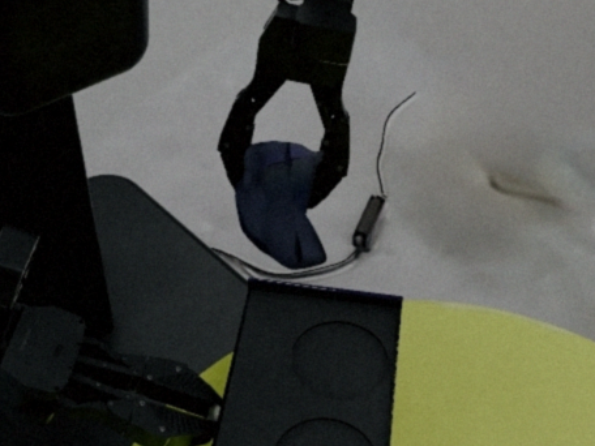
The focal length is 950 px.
<question>Let me know whether the surface at (218, 282) is farther from the camera than 3.2 m.
Options: Yes | No</question>
<answer>No</answer>
<question>Depth estimate for the dark blue cloth at pixel (272, 163), please.
Options: 1.404 m | 0.879 m</question>
<answer>0.879 m</answer>
<question>distance from camera to the surface at (308, 43)?
Options: 1.186 m | 0.737 m</question>
<answer>0.737 m</answer>
<question>How far into the scene is the surface at (338, 393), counting from the camera?
Options: 0.537 m | 0.797 m | 0.361 m | 1.183 m</question>
<answer>0.797 m</answer>
<question>Estimate, in the real 3D scene, the distance from the dark blue cloth at pixel (272, 163) to the surface at (308, 43).
Options: 0.168 m | 0.333 m</question>
<answer>0.168 m</answer>
